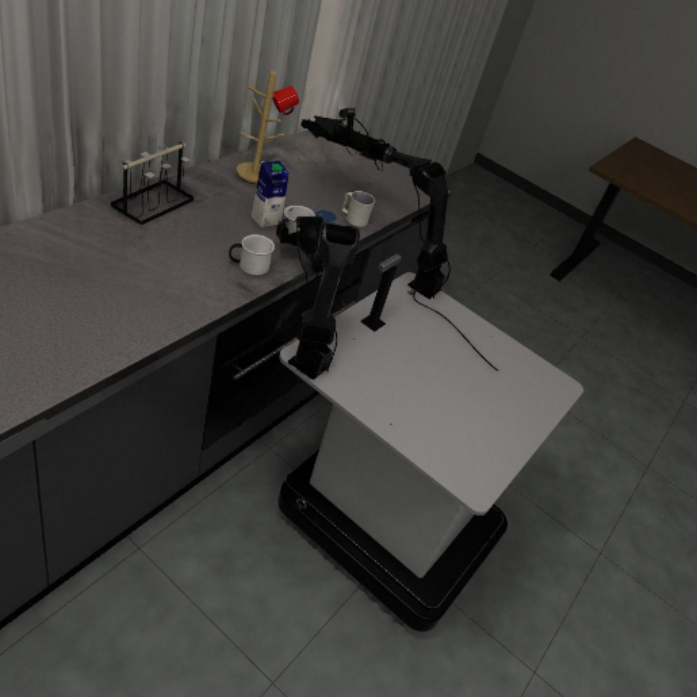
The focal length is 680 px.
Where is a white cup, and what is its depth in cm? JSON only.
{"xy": [260, 260], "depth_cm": 198.9}
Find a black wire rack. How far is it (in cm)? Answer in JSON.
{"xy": [149, 157], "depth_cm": 203.9}
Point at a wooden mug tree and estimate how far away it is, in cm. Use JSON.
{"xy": [251, 173], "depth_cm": 242.6}
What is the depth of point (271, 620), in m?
2.13
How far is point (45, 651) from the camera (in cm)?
190.9
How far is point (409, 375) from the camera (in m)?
2.01
